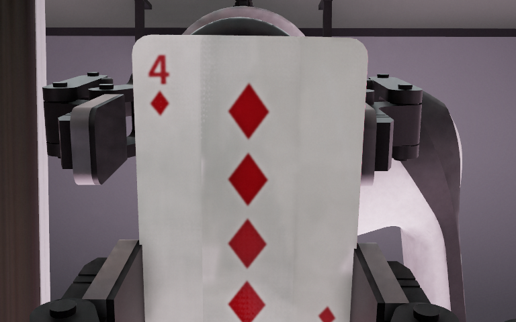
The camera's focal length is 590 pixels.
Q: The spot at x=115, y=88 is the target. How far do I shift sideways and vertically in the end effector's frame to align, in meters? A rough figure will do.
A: Left by 0.05 m; up by 0.04 m
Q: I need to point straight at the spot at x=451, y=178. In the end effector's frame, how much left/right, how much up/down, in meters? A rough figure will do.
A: Right by 0.13 m; down by 0.04 m
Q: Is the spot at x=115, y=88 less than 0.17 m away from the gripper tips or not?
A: Yep
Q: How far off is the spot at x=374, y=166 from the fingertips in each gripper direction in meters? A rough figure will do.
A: Right by 0.03 m; up by 0.03 m; forward by 0.01 m
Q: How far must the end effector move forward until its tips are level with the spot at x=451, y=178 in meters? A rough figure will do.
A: Approx. 0.23 m
